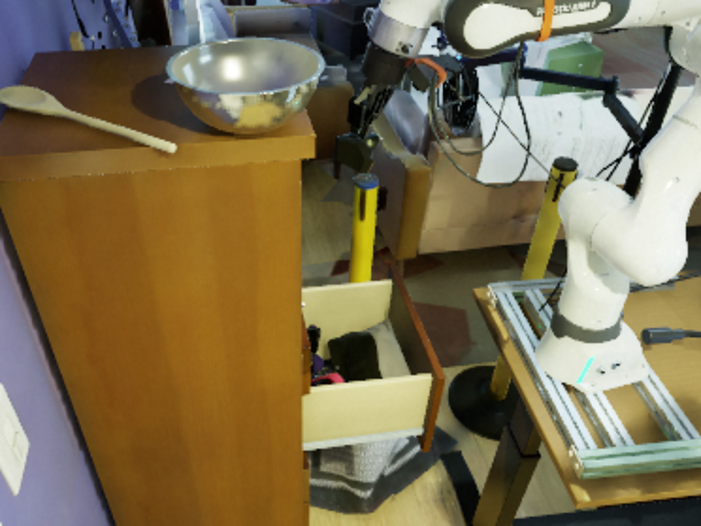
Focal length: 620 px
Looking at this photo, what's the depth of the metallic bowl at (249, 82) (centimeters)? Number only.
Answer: 87.1
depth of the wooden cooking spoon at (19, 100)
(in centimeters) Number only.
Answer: 83.5
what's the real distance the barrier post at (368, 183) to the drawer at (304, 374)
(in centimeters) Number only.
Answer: 66.1
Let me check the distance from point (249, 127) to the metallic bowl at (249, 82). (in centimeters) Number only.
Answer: 14.9
